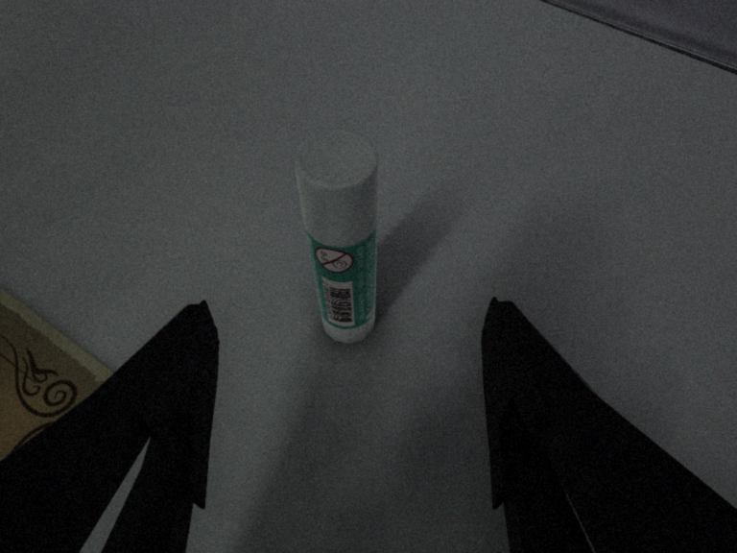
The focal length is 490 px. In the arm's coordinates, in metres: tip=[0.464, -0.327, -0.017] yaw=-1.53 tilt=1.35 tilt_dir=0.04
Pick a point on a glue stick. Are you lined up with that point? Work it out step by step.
Glue stick: at (342, 209)
Going straight down, the gripper lands at: (355, 405)
Error right in the picture ≈ -0.001 m
Error up in the picture ≈ 0.022 m
Picture right, in the arm's axes = (cos(yaw), sin(yaw)) = (cos(-1.53), sin(-1.53)) = (0.041, -0.999)
Picture up, in the arm's axes = (-sin(yaw), cos(yaw)) = (0.999, 0.041)
Move = error right × picture right + error up × picture up = -0.001 × (0.041, -0.999) + 0.022 × (0.999, 0.041) = (0.022, 0.002) m
Goal = tip + move = (0.464, -0.327) + (0.022, 0.002) = (0.486, -0.325) m
Distance to move = √(0.022² + 0.002²) = 0.022 m
Lined up (within 0.02 m)? 0.022 ≥ 0.02, so no
